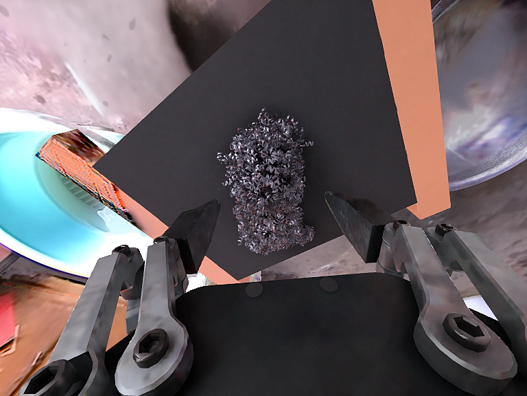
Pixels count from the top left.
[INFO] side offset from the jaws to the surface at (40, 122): 32.5 cm to the left.
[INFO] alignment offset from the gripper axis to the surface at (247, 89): 1.7 cm to the left / 7.2 cm up.
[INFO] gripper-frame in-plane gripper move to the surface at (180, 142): 6.9 cm to the left / 3.9 cm up.
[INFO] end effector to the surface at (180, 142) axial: 1.3 cm.
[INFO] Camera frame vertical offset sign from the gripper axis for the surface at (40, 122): Up.
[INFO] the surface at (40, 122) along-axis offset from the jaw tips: 15.5 cm.
